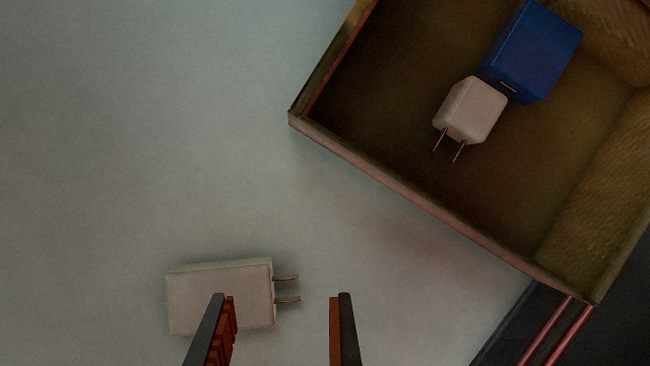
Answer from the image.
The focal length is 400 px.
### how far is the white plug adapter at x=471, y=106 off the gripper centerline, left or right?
right: 9.1cm

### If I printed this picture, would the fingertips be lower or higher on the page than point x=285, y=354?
higher

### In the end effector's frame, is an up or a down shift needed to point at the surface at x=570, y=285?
down

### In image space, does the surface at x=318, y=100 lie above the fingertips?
yes

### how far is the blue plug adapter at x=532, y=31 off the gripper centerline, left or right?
right: 12.6cm

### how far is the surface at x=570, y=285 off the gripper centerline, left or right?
right: 12.9cm

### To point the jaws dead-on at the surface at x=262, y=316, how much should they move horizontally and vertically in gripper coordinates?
left: 1.9cm, then down: 5.9cm

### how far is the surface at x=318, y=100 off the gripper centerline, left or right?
right: 1.1cm

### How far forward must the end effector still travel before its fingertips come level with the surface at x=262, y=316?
5.4cm

